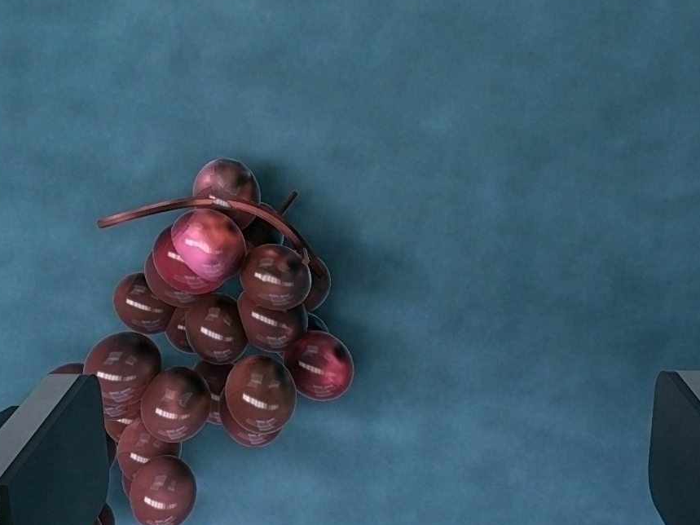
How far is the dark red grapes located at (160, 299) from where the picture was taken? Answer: The dark red grapes located at (160, 299) sits about 277 millimeters away.
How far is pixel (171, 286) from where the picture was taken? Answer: Pixel (171, 286) sits about 264 millimeters away.
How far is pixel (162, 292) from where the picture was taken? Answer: Pixel (162, 292) sits about 266 millimeters away.
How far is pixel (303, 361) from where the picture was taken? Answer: Pixel (303, 361) sits about 267 millimeters away.
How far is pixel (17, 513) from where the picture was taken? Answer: Pixel (17, 513) sits about 111 millimeters away.
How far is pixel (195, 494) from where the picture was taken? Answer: Pixel (195, 494) sits about 258 millimeters away.
